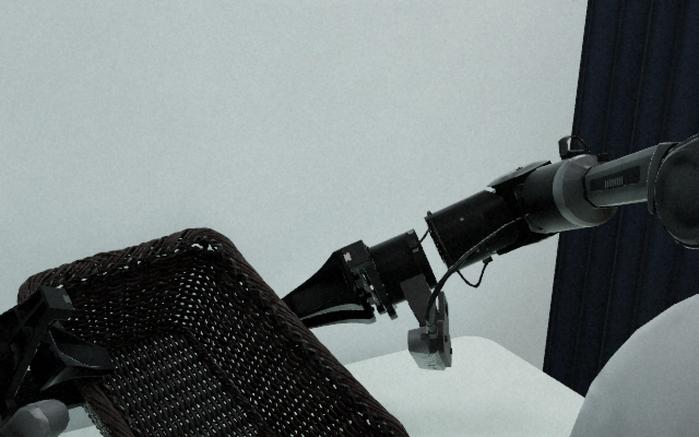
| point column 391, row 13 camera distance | 847 millimetres |
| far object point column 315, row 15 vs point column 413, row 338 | point column 315, row 15 |
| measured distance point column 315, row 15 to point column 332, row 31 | 26 millimetres |
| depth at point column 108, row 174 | 733 millimetres |
